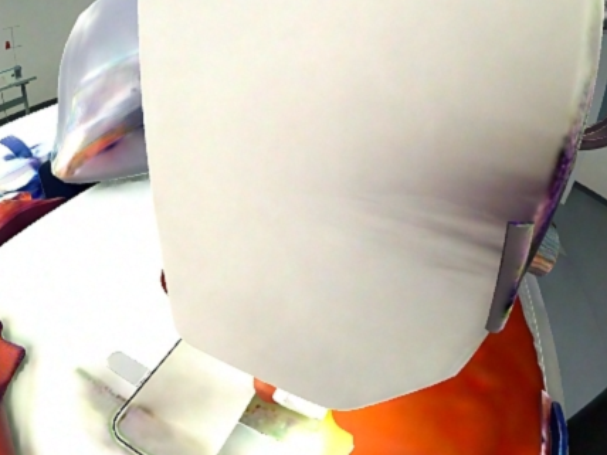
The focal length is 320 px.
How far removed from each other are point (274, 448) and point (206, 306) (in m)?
0.103

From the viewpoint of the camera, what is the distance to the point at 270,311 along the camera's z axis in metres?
0.076

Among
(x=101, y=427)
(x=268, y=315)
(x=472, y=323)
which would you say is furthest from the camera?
(x=101, y=427)

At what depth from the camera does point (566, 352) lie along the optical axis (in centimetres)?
117.5

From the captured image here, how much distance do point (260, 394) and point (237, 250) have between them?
125 millimetres

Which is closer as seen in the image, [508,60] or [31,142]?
[508,60]

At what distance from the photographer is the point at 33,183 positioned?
40.0 centimetres

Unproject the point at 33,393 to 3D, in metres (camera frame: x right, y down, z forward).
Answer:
(-0.159, 0.096, 0.124)

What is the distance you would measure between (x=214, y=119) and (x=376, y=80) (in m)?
0.030

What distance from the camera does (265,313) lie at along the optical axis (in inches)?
3.05

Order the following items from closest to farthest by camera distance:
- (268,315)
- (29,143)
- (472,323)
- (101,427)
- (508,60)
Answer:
1. (508,60)
2. (472,323)
3. (268,315)
4. (101,427)
5. (29,143)

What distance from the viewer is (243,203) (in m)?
0.064

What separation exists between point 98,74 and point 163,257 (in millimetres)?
330

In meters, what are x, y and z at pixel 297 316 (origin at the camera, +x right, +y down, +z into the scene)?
(-0.001, 0.021, 0.074)

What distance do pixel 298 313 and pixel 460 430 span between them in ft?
0.486

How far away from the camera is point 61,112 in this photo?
346 millimetres

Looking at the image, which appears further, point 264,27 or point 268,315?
point 268,315

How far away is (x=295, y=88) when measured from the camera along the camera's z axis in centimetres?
4.9

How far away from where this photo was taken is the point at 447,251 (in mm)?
51

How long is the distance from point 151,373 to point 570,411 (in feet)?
5.268

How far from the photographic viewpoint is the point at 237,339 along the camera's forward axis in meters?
0.088

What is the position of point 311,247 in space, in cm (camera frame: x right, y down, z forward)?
(0.2, 0.4, 6.2)

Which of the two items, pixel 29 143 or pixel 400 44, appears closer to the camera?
pixel 400 44
